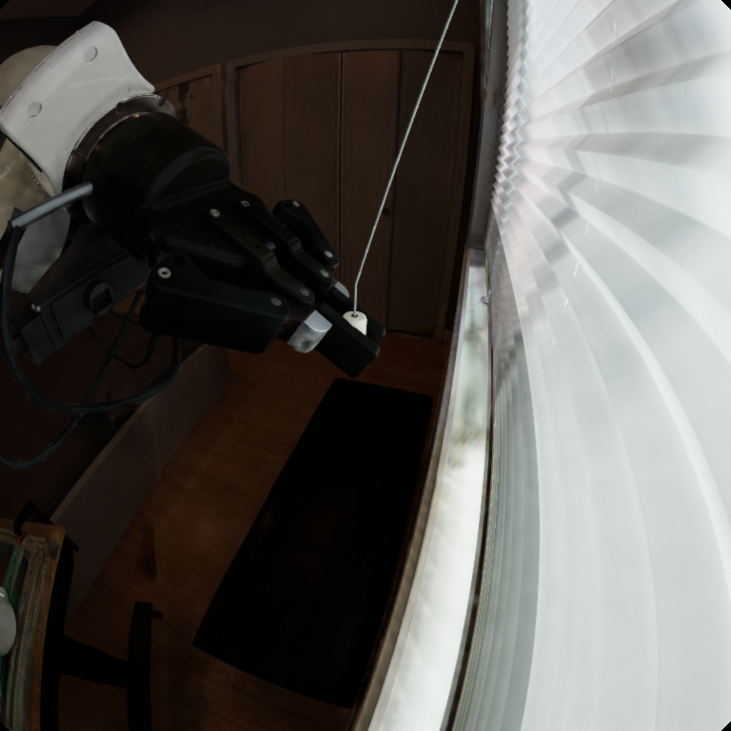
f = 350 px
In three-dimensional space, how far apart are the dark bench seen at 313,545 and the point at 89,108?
The estimated distance from the point at 89,108 to the dark bench seen at 313,545 is 101.5 cm.

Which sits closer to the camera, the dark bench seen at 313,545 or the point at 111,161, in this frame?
In the comparison between the dark bench seen at 313,545 and the point at 111,161, the closer to the camera is the point at 111,161.

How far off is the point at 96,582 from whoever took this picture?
The point at 96,582 appears at a camera distance of 100.4 cm.

